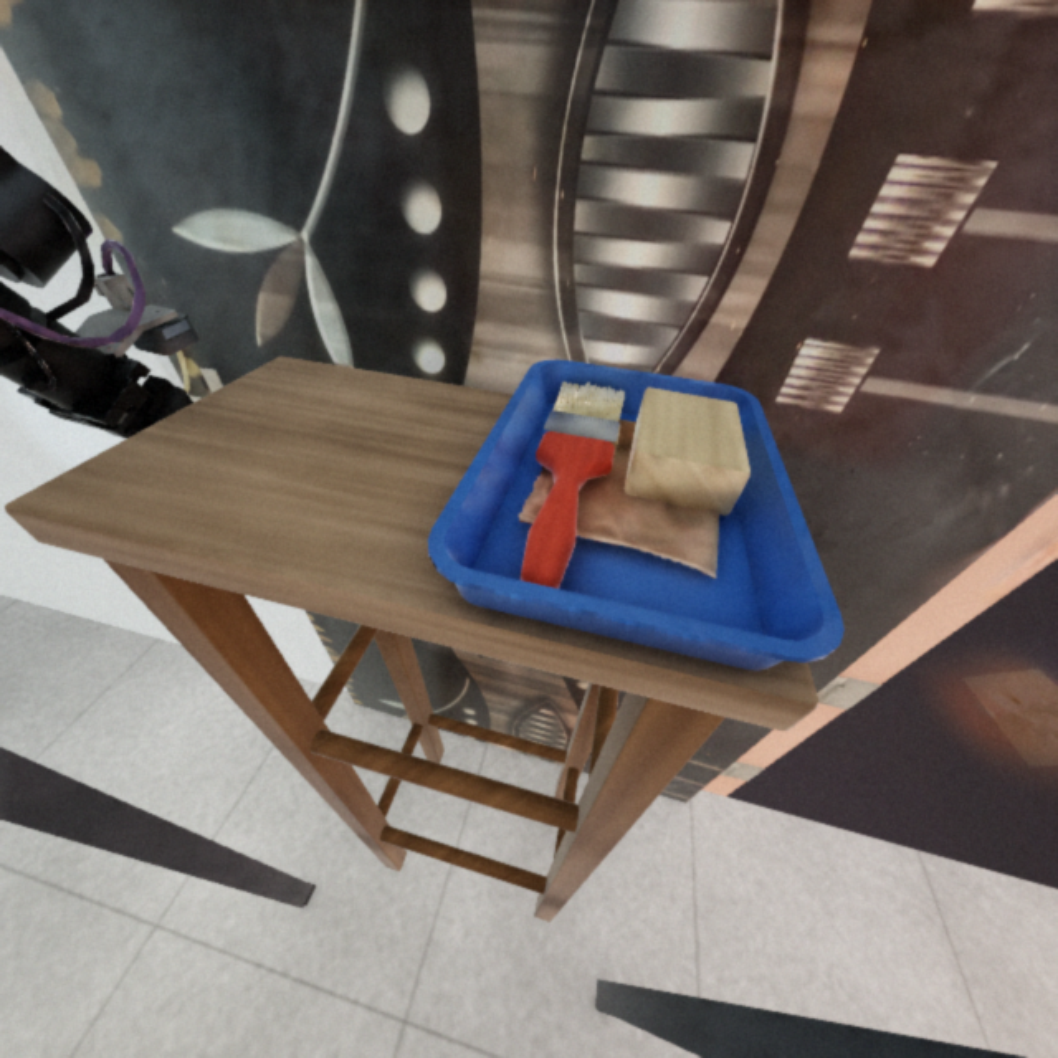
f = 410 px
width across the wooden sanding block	0.06 metres
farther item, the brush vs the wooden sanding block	the wooden sanding block
